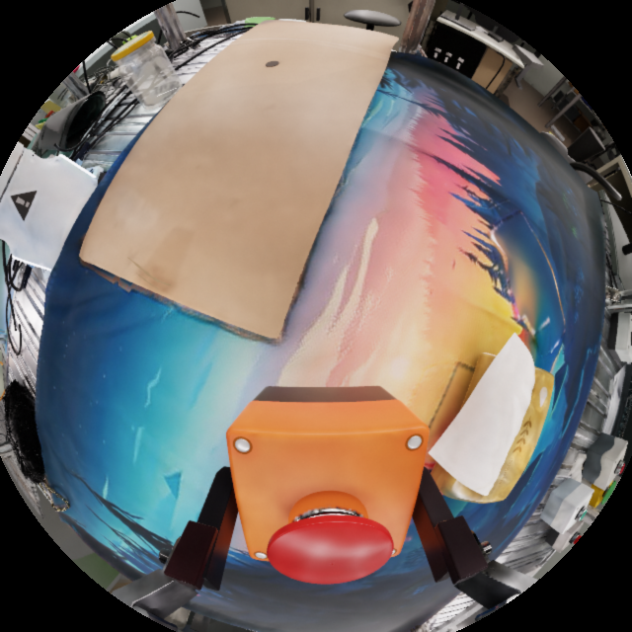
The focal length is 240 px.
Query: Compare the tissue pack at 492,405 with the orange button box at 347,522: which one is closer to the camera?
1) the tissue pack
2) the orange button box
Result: 2
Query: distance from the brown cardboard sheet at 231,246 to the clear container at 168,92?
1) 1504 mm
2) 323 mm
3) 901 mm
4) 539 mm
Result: 2
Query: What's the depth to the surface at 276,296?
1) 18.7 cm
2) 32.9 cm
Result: 1
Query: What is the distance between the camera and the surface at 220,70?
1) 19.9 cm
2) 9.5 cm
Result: 1
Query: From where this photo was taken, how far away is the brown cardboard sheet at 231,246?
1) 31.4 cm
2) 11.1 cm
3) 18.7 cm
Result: 3
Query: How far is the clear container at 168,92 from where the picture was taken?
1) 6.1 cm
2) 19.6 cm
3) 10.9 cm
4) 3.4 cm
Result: 2
